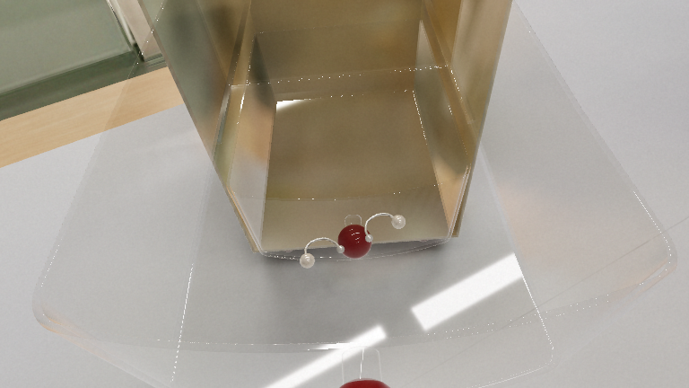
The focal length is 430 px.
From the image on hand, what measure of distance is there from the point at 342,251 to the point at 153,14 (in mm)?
103

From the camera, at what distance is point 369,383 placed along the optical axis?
0.086 meters

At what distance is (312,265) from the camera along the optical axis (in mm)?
143

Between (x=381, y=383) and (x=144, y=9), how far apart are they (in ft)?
0.442

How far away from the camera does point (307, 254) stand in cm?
14.2

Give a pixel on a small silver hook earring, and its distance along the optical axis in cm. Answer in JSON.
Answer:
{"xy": [396, 221], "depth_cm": 14.9}

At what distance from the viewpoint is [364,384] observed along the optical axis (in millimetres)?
85

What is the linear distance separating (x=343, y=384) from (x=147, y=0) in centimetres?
13.4

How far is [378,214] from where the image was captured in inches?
6.09

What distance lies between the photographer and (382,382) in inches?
3.50

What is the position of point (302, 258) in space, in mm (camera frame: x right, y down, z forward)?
(-14, 21, 142)

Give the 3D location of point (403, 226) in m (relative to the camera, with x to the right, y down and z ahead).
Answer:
(0.020, 0.011, 0.150)

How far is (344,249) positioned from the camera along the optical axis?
0.146 meters

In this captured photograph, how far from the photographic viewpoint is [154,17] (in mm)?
148
